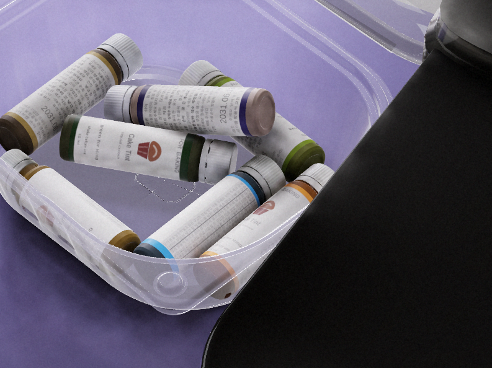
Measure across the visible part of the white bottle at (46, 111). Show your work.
Real size ≈ 6.8 cm
Endpoints: (1, 146), (115, 60)
Apparent size = √((115 − 1)² + (146 − 60)²) = 143 px
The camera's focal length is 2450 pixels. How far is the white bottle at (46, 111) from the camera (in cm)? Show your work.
Depth = focal length × real size ÷ apparent size = 2450 × 6.8 ÷ 143 = 116.5 cm
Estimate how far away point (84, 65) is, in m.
1.139
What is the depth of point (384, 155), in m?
0.739
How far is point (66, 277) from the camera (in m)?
1.088
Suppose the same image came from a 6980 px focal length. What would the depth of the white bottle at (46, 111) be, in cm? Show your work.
Depth = focal length × real size ÷ apparent size = 6980 × 6.8 ÷ 143 = 331.9 cm
